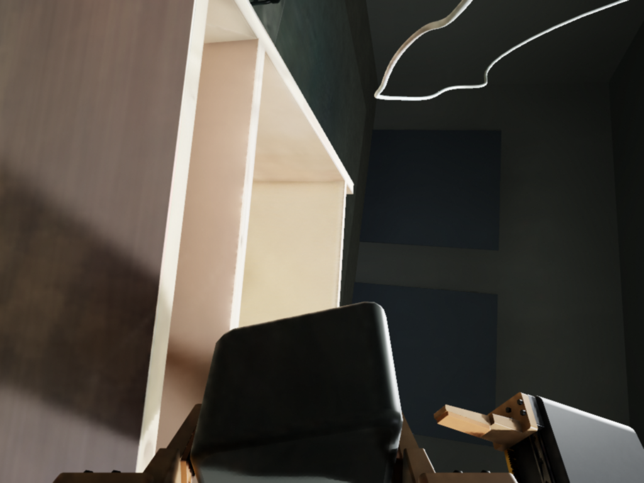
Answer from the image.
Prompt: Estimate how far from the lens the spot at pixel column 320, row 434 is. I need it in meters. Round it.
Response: 0.14 meters

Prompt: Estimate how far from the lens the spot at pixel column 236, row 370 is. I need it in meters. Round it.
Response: 0.17 meters

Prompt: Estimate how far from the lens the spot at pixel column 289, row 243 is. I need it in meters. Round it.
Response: 0.81 meters

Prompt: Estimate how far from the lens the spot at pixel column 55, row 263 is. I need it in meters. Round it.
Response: 0.29 meters

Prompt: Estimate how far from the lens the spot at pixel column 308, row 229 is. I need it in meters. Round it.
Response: 0.81 meters

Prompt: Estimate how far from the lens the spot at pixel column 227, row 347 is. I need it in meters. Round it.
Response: 0.18 meters

